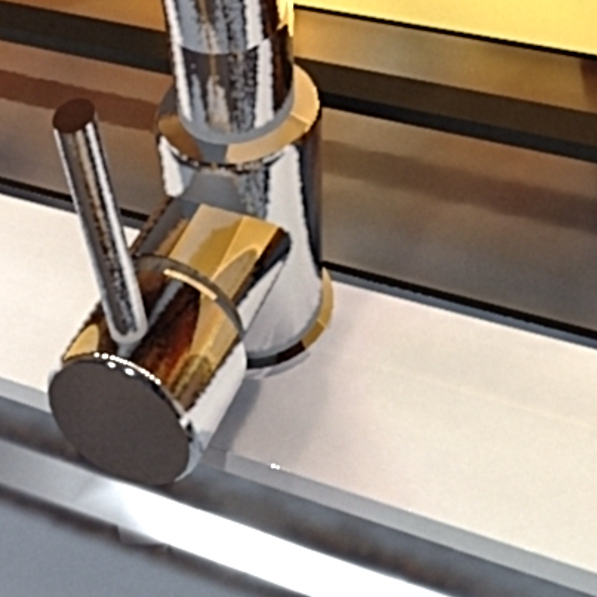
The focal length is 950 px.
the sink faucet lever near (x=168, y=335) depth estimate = 216mm
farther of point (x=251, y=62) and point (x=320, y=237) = point (x=320, y=237)
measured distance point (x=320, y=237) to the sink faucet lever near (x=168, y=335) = 71mm
